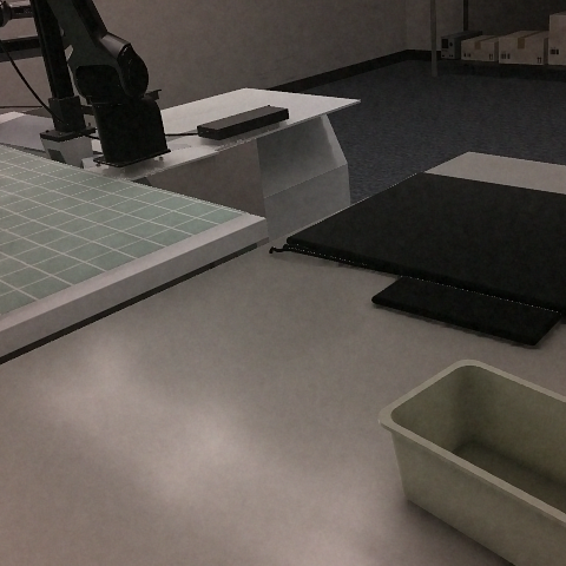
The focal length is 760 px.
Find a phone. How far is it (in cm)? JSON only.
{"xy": [526, 323], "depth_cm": 66.5}
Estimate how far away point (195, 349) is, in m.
0.693
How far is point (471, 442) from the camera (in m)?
0.530
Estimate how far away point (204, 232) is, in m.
0.886
